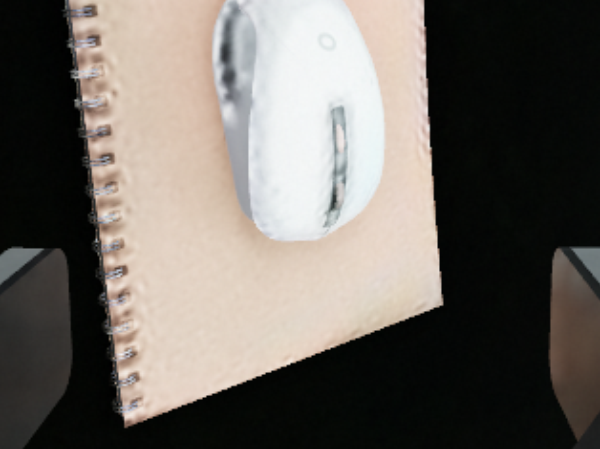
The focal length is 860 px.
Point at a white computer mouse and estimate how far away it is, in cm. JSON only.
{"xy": [327, 155], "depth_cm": 30.1}
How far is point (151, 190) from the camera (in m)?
0.304
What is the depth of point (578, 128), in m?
0.443
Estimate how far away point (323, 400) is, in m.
0.369
